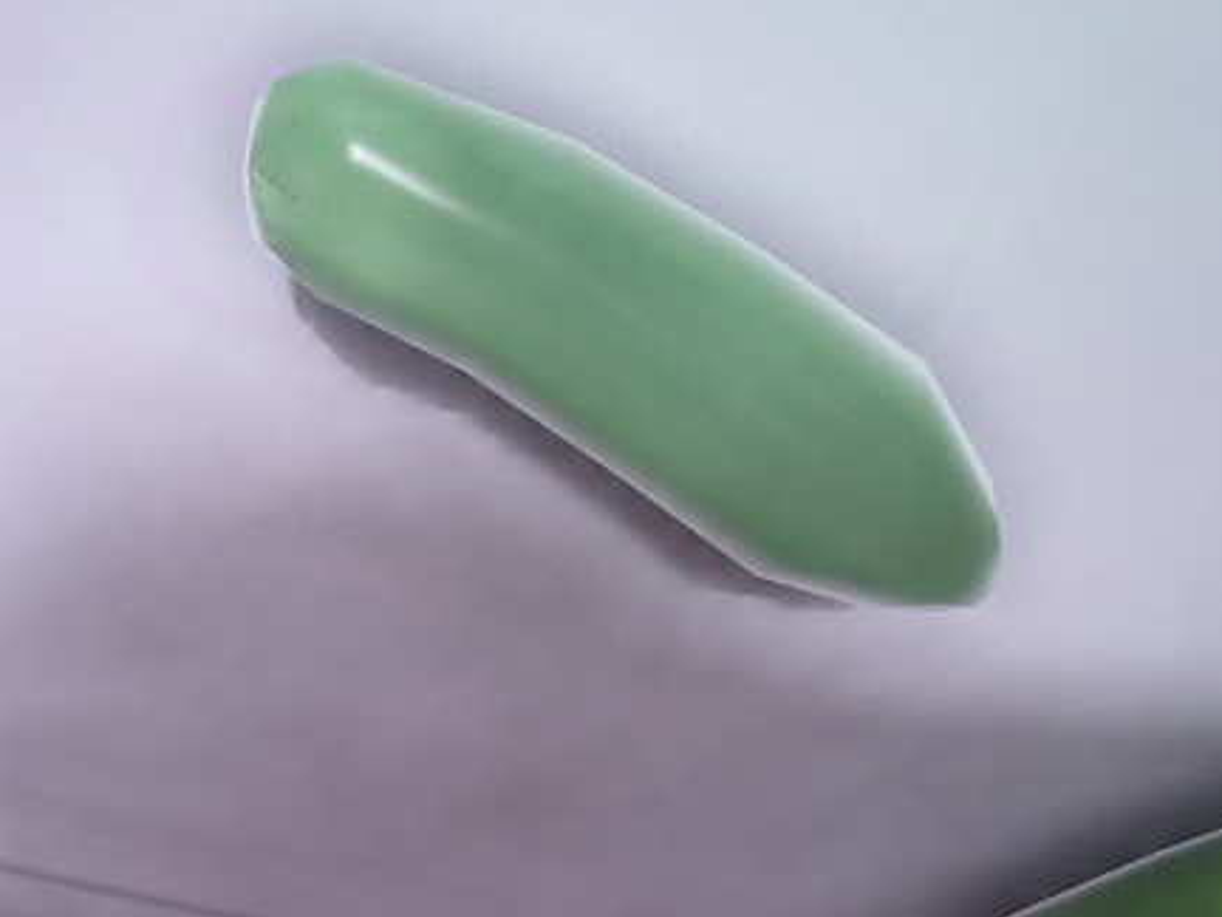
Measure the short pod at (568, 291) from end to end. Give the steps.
Physical span ≈ 4.9 cm
Endpoints: (261, 96), (1003, 568)
Span in the image = √((1003 − 261)² + (568 − 96)²) = 879 px
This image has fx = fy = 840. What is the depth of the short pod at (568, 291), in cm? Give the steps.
Depth = focal length × physical span / span in the image = 840 × 4.9 / 879 = 4.7 cm
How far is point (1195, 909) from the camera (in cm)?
7.7
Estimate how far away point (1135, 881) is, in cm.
8.3
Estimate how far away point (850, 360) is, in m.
0.05
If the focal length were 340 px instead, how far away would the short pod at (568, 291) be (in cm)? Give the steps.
Depth = focal length × physical span / span in the image = 340 × 4.9 / 879 = 1.9 cm
